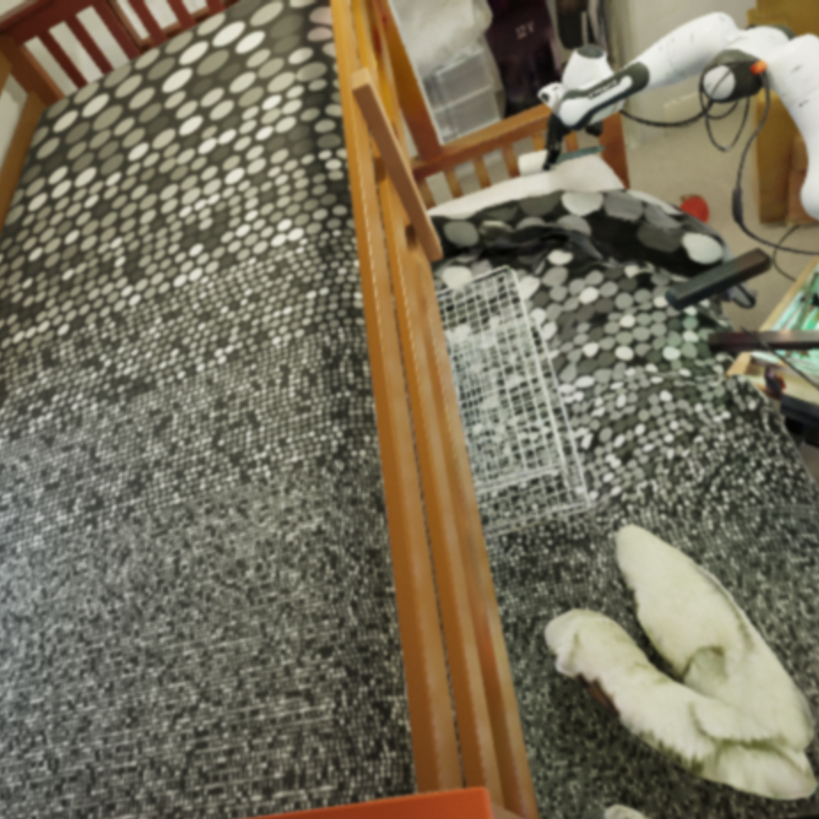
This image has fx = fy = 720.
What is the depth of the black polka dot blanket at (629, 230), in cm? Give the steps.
True size ~ 70.7 cm
Edge pixels: (481, 209), (728, 244)
Size in the image = sqrt((728 - 481)**2 + (244 - 209)**2) = 249 px
Depth = focal length * true size / size in the image = 720 * 70.7 / 249 = 204.4 cm
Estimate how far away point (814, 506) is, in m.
1.542
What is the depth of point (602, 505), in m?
1.659
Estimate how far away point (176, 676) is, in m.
0.851
